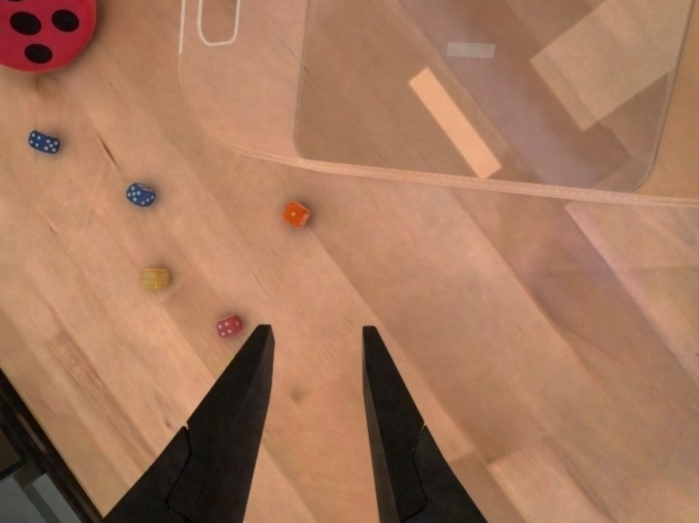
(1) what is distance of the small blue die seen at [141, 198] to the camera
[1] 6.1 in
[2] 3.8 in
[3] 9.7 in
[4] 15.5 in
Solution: 3
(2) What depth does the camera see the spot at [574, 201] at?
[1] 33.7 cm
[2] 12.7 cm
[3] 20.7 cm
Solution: 3
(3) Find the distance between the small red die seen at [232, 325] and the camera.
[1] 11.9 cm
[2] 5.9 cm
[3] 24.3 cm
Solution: 3
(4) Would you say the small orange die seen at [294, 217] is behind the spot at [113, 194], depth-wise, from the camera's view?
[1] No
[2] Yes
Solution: 1
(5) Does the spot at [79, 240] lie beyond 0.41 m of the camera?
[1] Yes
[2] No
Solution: 2
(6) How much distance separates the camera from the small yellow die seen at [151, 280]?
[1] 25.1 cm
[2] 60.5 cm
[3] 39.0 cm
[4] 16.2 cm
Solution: 1
